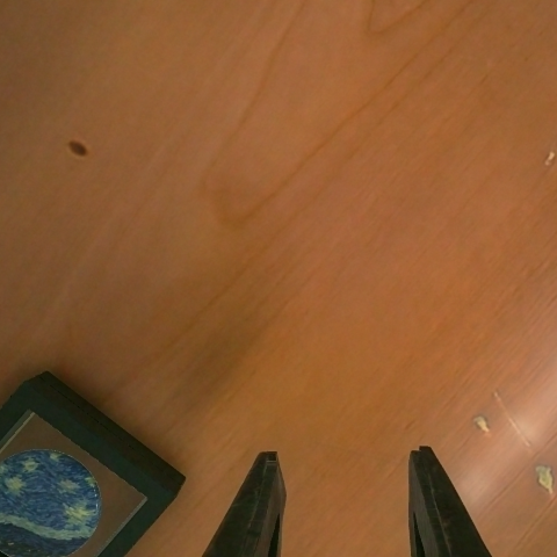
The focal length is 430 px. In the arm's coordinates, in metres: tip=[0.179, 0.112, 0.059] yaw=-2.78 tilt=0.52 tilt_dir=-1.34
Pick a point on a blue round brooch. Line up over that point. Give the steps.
Blue round brooch: at (15, 518)
Spot straight below the gripper: (333, 380)
Error right in the picture ≈ -0.117 m
Error up in the picture ≈ -0.044 m
Picture right, in the arm's axes = (cos(yaw), sin(yaw)) = (cos(-2.78), sin(-2.78)) = (-0.935, -0.354)
Picture up, in the arm's axes = (-sin(yaw), cos(yaw)) = (0.354, -0.935)
Move = error right × picture right + error up × picture up = -0.117 × (-0.935, -0.354) + (-0.044) × (0.354, -0.935) = (0.094, 0.083) m
New position = tip + move = (0.179, 0.112) + (0.094, 0.083) = (0.273, 0.195) m
Length of the move = √(0.094² + 0.083²) = 0.125 m
Lined up before moving (within 0.02 m)? 0.125 ≥ 0.02, so no
